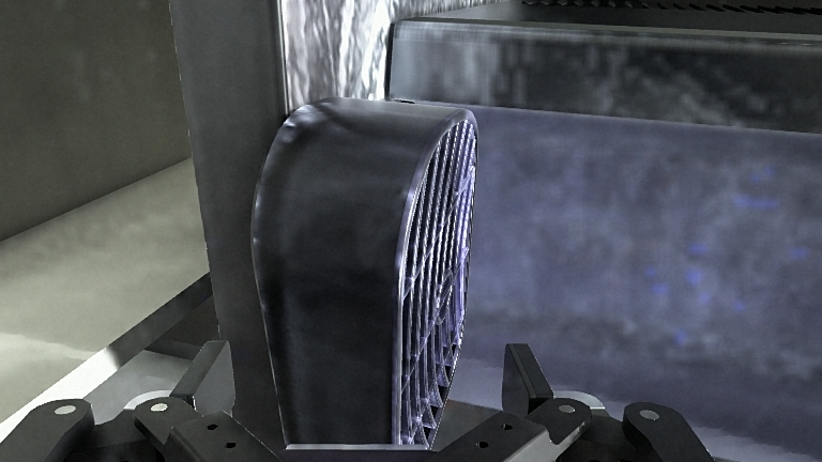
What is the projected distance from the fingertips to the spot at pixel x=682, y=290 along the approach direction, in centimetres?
10.0 centimetres
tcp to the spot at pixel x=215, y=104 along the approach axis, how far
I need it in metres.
0.007 metres
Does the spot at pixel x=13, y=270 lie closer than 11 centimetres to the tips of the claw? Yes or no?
no
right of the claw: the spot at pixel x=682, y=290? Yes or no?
yes
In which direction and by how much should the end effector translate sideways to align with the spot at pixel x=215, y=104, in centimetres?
4.6 centimetres left
